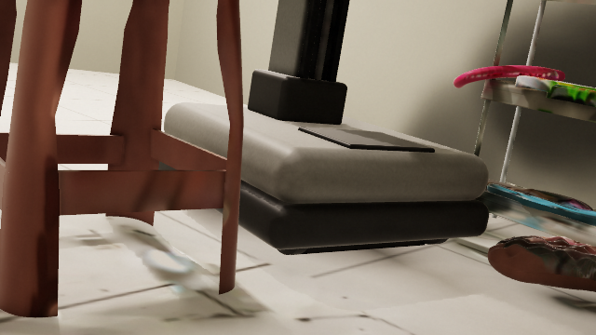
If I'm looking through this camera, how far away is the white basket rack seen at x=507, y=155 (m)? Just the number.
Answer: 1.55
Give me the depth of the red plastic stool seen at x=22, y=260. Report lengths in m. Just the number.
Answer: 0.71
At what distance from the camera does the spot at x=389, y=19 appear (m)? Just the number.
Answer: 2.31
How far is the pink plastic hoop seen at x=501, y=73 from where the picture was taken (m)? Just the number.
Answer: 1.38
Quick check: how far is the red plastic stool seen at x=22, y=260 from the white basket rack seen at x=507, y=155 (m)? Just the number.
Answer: 1.17
